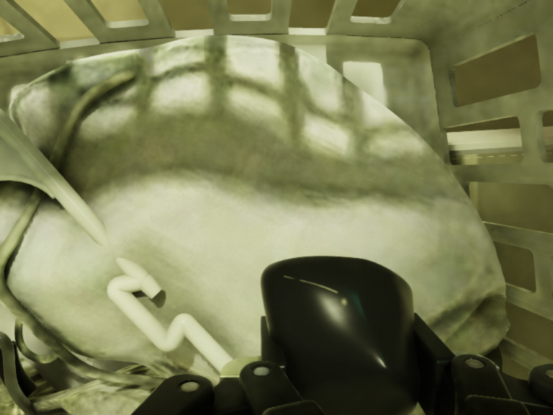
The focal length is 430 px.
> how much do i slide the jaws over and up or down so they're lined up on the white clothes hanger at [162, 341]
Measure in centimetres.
left 7.0, down 0.8
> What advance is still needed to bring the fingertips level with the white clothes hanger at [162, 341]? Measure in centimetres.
1.6
